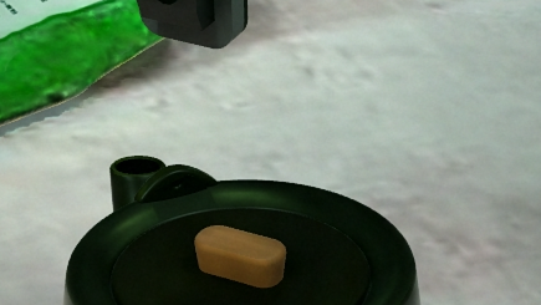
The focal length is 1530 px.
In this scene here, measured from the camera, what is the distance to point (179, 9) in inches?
11.84

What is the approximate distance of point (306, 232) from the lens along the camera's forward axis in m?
0.36

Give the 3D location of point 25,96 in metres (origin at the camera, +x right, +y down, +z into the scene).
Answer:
(-0.085, -0.020, 0.532)

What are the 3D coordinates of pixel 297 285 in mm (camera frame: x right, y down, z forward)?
(6, 30, 342)

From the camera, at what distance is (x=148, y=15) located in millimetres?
307

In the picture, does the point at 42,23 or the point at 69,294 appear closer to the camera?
the point at 69,294

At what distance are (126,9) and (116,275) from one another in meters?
0.24

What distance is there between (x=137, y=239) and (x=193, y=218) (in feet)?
0.05

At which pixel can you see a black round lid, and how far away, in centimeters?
[182,295], 33.9 centimeters

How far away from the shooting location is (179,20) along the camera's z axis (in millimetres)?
304

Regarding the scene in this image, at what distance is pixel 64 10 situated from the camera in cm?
56.3

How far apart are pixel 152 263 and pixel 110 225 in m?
0.02

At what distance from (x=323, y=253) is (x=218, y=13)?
7.4 cm

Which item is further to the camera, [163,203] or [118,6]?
[118,6]

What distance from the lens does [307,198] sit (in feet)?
1.23

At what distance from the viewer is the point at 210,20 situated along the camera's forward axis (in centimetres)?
30.5

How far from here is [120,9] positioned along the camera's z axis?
57.1 centimetres

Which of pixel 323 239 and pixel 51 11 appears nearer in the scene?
pixel 323 239
